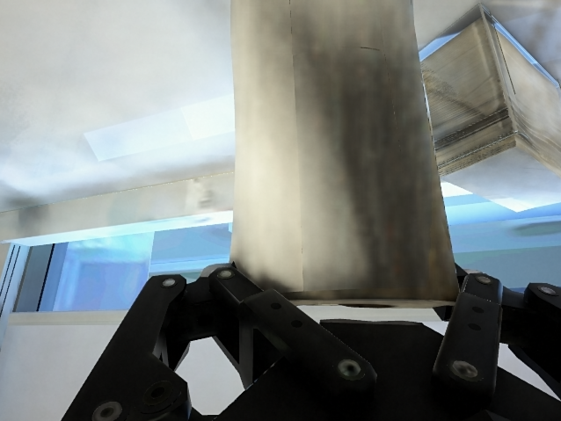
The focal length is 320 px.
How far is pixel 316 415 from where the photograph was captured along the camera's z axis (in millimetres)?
66

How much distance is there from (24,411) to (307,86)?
1128 millimetres

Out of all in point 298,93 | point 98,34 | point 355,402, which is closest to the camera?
point 355,402

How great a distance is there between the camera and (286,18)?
13.8cm

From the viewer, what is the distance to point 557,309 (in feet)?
0.33

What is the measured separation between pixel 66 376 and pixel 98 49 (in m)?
0.81

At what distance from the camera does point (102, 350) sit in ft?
2.65

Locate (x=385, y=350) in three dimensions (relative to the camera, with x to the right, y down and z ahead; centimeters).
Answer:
(2.8, 3.7, 8.5)

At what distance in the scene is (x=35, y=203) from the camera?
97.3cm

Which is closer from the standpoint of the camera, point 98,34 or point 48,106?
point 98,34

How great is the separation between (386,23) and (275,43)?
4.7cm

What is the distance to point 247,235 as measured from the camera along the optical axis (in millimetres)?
120

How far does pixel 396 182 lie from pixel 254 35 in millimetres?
92

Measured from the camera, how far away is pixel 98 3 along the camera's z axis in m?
0.38

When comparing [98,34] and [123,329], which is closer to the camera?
[123,329]

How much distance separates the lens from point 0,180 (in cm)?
82.4

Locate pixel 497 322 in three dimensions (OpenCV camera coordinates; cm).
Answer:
(5.9, 3.0, 8.7)

